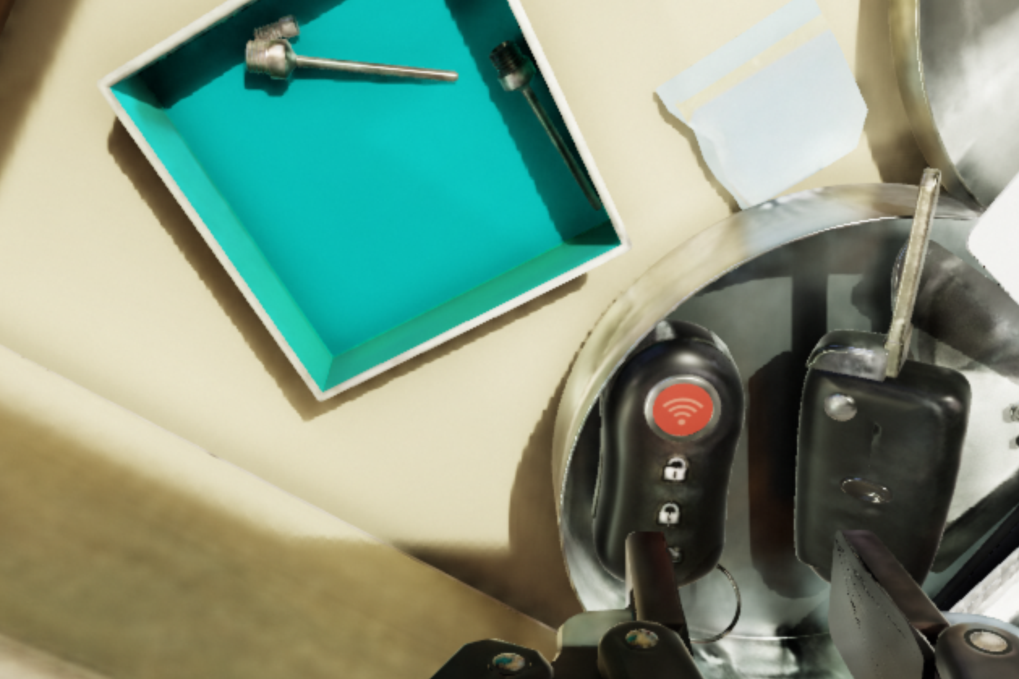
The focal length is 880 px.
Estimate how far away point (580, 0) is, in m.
0.164
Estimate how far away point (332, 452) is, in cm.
20.9
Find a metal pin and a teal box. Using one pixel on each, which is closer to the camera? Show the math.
Metal pin: at (260, 60), depth ≈ 15.8 cm
Teal box: at (454, 211), depth ≈ 17.9 cm
Compare the depths: 15.8 < 17.9
Closer: metal pin
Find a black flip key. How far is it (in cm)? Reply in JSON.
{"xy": [886, 410], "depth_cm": 17.5}
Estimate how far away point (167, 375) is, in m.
0.197
